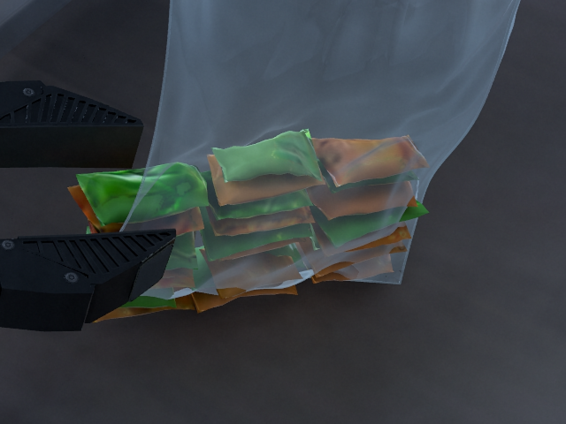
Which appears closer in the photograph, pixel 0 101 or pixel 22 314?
pixel 22 314

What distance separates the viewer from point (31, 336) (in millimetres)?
572

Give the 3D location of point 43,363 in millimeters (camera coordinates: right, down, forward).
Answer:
(-112, 71, 563)

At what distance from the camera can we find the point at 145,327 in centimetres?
58.3

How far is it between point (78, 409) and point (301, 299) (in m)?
0.126

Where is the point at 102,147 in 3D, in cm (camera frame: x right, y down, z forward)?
(-8.0, -2.9, 53.0)

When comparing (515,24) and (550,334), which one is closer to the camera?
(550,334)

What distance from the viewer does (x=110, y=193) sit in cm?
50.3

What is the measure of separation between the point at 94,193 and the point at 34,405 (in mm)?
110

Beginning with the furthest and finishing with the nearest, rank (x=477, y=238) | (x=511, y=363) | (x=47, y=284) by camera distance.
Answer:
(x=477, y=238)
(x=511, y=363)
(x=47, y=284)

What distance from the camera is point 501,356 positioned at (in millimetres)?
598

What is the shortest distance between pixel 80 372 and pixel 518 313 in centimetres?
22.3

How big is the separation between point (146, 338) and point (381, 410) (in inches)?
4.62

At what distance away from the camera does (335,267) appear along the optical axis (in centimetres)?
57.6

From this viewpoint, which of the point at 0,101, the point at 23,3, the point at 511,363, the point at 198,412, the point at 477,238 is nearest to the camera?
the point at 0,101

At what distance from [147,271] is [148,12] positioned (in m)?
0.288

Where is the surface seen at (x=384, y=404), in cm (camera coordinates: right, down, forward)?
(4.8, 9.1, 57.1)

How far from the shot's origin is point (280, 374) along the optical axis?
22.63 inches

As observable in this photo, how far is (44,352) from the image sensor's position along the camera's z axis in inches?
22.30

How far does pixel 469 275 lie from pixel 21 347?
0.758 ft

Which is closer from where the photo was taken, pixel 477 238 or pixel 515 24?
pixel 477 238

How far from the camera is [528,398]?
584 millimetres

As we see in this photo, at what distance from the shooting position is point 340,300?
1.995 ft
